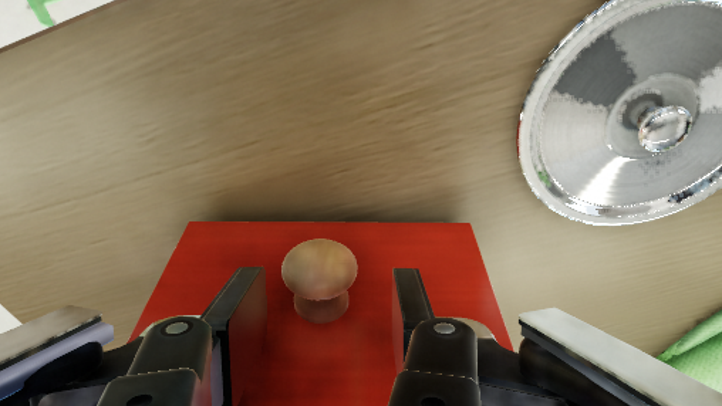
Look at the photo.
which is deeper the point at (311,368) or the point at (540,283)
point at (540,283)
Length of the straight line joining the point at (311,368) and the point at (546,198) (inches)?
4.7
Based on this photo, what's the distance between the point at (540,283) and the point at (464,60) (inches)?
4.6
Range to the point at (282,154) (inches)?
7.2
